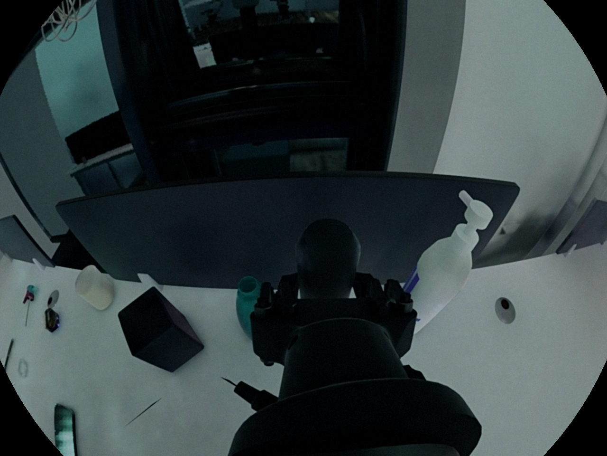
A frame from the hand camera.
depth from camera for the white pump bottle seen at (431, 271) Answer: about 23.2 cm
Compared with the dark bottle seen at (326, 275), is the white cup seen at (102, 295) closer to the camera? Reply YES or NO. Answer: NO
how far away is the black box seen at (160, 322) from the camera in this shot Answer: about 33.6 cm
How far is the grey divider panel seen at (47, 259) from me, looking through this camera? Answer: about 38.3 cm
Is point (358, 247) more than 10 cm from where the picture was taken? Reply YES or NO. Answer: YES
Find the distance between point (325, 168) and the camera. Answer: about 85.6 cm
